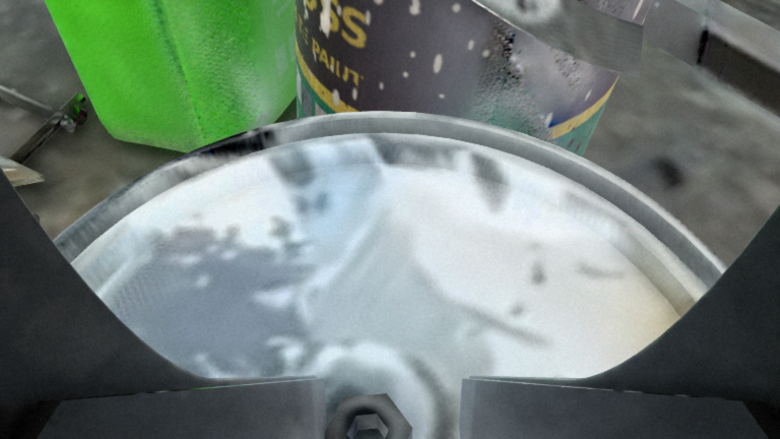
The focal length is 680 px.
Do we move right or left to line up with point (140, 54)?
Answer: Left
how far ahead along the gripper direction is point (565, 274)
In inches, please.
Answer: Roughly 1.5 inches
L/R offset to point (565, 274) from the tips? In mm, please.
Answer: Right by 38 millimetres
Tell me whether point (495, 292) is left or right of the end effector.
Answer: Right
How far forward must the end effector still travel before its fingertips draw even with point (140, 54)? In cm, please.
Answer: Roughly 24.5 centimetres
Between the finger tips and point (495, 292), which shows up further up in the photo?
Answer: Point (495, 292)
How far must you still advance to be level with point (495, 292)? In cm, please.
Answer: Roughly 3.4 centimetres
